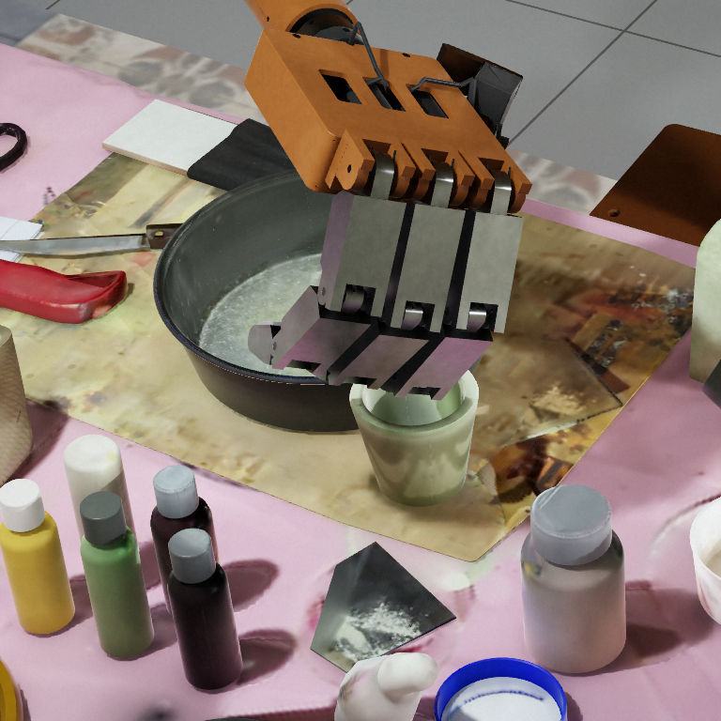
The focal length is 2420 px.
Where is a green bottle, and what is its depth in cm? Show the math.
Location: (114, 608)
Endpoints: (90, 599), (145, 587)
Apparent size = sqrt((145 - 90)^2 + (599 - 587)^2) = 56 px
Physical size ≈ 3.2 cm
Depth = focal length * physical size / apparent size = 2420 * 3.2 / 56 = 138.3 cm
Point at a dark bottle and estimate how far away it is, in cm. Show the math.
Location: (201, 637)
Endpoints: (176, 633), (235, 621)
Apparent size = sqrt((235 - 176)^2 + (633 - 621)^2) = 60 px
Physical size ≈ 3.4 cm
Depth = focal length * physical size / apparent size = 2420 * 3.4 / 60 = 137.1 cm
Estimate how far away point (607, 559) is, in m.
1.32
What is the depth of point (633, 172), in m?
2.40
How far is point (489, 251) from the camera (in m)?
1.32
